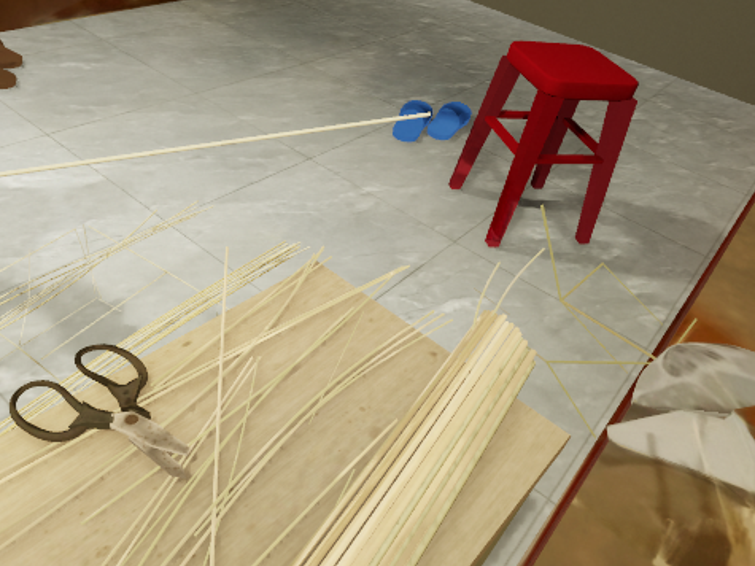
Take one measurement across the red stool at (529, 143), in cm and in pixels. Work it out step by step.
Actual span ≈ 37.9 cm
Endpoints: (473, 124), (613, 172)
Span in pixels = √((613 − 473)² + (172 − 124)²) = 148 px
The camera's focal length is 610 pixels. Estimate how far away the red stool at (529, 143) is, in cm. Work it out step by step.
Distance from the camera = focal length × actual span ÷ span in pixels = 610 × 37.9 ÷ 148 = 156.2 cm
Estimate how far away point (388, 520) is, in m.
0.486
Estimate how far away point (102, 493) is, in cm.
49.4
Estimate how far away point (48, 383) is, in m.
0.557
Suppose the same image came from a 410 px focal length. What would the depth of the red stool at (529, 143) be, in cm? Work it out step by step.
Distance from the camera = focal length × actual span ÷ span in pixels = 410 × 37.9 ÷ 148 = 105.0 cm
